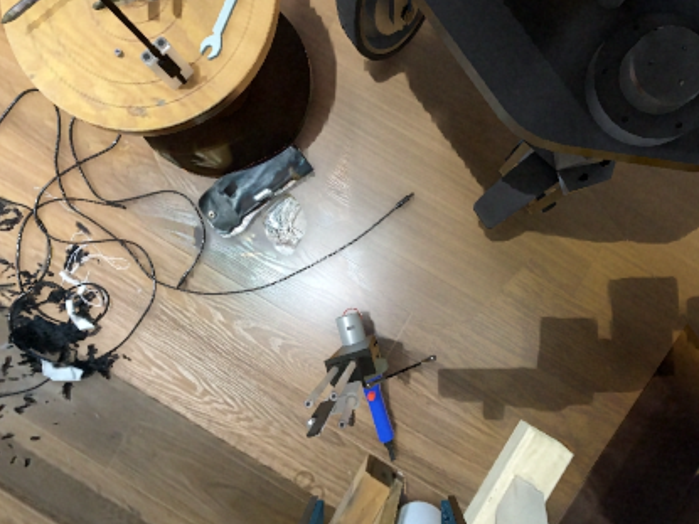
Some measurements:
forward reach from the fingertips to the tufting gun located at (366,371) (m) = 0.211
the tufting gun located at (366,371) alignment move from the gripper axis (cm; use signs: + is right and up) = (-2.5, 2.1)
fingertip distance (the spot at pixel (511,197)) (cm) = 33.7
